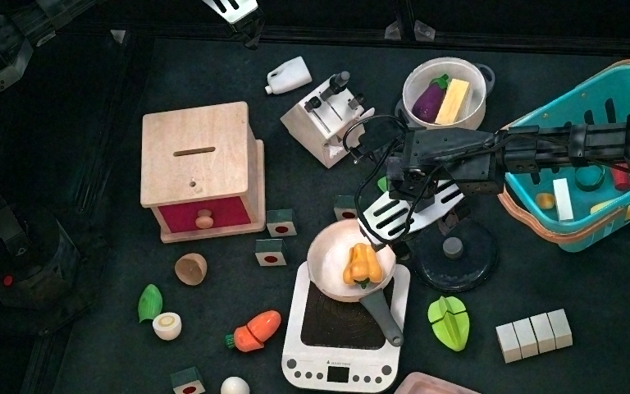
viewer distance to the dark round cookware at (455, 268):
2.10 m
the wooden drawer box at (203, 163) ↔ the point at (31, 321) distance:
0.32 m
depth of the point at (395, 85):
2.29 m
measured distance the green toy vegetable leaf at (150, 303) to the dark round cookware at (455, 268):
0.42 m
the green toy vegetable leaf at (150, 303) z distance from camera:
2.16 m
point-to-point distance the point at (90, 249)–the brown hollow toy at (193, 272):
0.15 m
